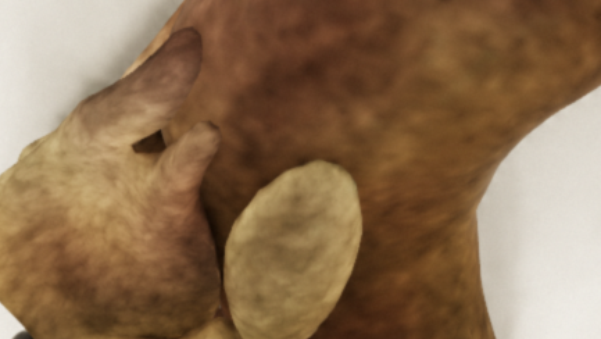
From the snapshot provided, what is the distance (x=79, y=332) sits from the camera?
102 mm

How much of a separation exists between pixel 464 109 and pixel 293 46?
1.9 centimetres

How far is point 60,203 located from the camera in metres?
0.102

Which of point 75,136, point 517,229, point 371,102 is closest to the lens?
point 371,102

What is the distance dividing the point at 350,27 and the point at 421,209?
2.6cm

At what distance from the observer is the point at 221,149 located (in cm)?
8.1

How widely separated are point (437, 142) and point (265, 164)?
0.061 feet

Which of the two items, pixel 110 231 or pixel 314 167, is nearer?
pixel 314 167

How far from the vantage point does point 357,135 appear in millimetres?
75

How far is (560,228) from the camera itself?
0.147 meters

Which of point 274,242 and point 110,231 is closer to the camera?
point 274,242

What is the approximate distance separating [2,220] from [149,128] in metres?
0.031

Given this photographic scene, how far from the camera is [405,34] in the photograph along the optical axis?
7.2 centimetres

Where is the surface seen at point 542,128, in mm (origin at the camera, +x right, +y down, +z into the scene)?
(46, -8, 135)

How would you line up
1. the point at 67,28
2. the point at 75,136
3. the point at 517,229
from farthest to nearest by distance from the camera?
the point at 517,229, the point at 67,28, the point at 75,136

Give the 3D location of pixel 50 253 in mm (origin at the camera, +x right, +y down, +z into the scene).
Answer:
(-35, 12, 103)

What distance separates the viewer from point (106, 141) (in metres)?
0.092

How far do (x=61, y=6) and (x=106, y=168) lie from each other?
0.139 feet

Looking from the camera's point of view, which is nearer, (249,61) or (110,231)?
(249,61)

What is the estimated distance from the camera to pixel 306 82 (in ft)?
0.245

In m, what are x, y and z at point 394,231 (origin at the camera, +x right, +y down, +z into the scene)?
(0.012, 0.008, 0.090)

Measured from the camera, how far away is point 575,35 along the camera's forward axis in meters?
0.074

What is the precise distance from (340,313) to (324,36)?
0.127 feet
